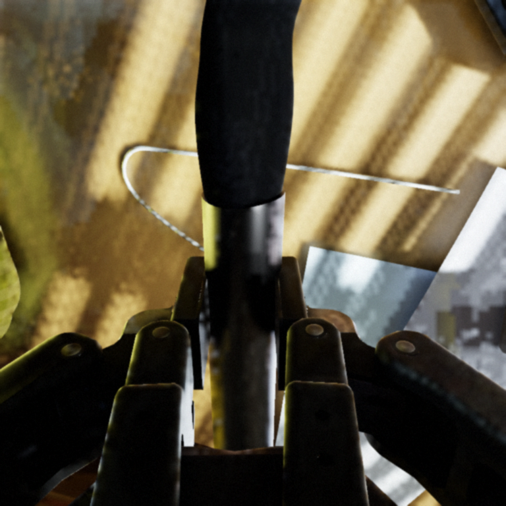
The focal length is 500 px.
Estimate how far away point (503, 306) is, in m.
0.267
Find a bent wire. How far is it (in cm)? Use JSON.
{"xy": [123, 163], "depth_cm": 23.0}
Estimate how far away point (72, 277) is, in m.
0.264
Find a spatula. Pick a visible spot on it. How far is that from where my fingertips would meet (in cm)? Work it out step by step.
Where the fingertips would meet: pixel (241, 283), depth ≈ 15.7 cm
Spatula: pixel (233, 219), depth ≈ 12.3 cm
Forward = object depth − fingertip depth = 12.3 − 15.7 = -3.4 cm
Right of the fingertips ≈ -0.1 cm
Down from the fingertips ≈ -1.8 cm
Straight-line distance = √(forward² + right² + down²) = √((-3.4)² + (-0.1)² + (-1.8)²) = 3.8 cm
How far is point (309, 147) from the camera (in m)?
0.229
